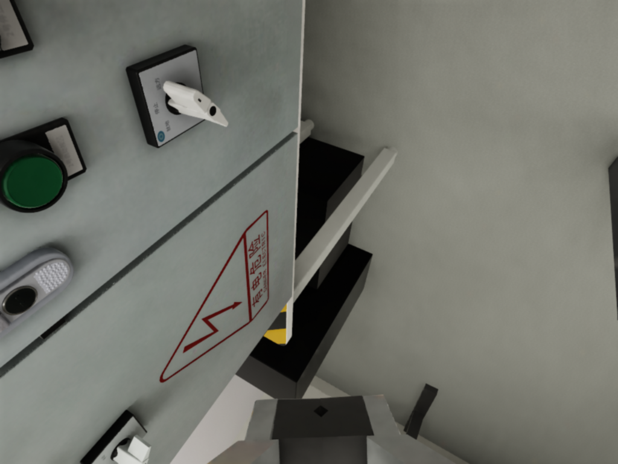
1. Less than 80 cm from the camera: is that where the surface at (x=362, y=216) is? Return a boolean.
false
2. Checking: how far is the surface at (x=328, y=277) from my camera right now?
151.3 cm
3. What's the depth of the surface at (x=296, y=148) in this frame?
43.4 cm
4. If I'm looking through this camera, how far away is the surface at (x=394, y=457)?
6.1 cm
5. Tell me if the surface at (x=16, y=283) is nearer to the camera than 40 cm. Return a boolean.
true
